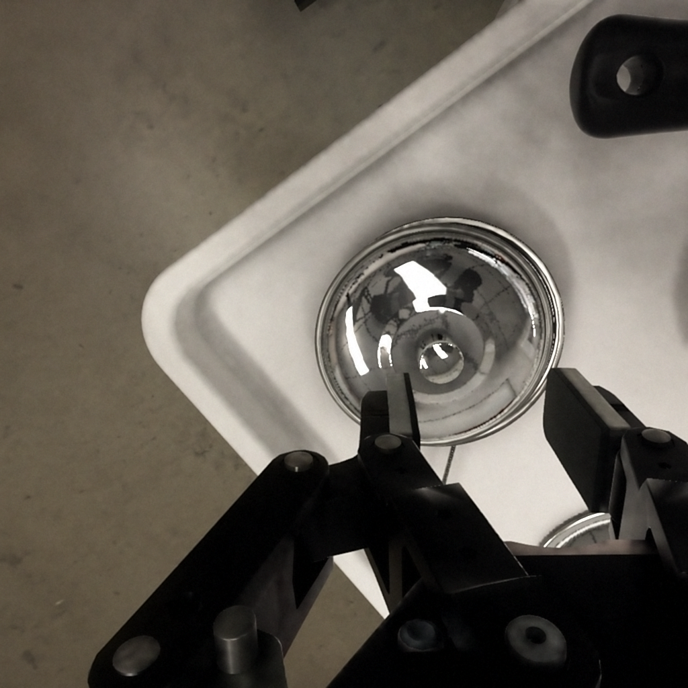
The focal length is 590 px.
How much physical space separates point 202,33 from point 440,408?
0.859 m

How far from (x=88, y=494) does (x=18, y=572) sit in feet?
0.875

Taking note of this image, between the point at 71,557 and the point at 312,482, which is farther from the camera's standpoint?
the point at 71,557

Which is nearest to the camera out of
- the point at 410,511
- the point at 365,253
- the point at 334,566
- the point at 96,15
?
the point at 410,511

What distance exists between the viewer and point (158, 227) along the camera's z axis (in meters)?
0.989

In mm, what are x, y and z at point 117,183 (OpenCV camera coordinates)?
(-373, -264, 967)

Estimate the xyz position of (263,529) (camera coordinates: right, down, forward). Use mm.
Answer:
(-14, 31, 99)

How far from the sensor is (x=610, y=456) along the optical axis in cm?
12.9

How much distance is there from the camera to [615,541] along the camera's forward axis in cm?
9.4

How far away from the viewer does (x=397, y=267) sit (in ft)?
0.713

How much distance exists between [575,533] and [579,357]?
0.310 ft

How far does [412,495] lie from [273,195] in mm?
154

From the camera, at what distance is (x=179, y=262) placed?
23.1 cm

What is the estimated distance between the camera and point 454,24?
875mm

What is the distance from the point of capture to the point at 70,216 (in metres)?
0.988

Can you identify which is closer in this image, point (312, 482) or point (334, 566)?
point (312, 482)

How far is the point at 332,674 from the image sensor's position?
1.312 m
